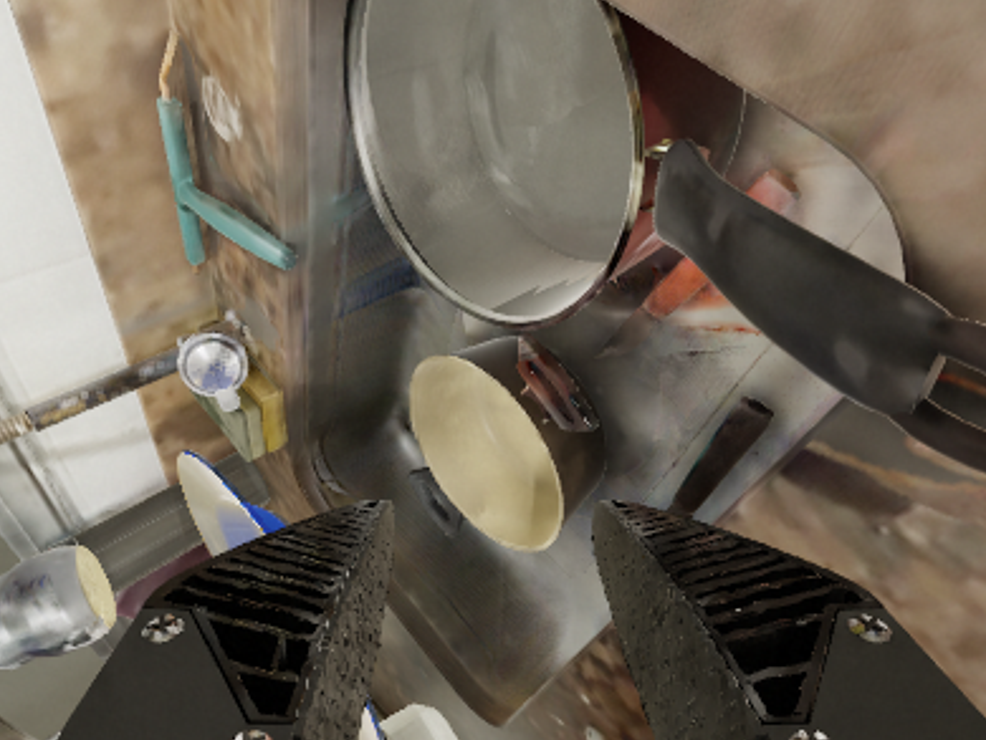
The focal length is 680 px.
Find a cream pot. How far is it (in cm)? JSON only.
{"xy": [474, 438], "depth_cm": 59.7}
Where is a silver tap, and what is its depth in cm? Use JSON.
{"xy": [61, 407], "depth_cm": 49.8}
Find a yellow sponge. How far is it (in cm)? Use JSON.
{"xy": [274, 410], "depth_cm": 58.6}
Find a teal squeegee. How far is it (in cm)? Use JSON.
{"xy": [185, 160], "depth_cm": 44.7}
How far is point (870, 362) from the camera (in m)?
0.170
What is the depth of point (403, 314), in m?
0.610
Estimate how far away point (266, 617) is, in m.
0.089
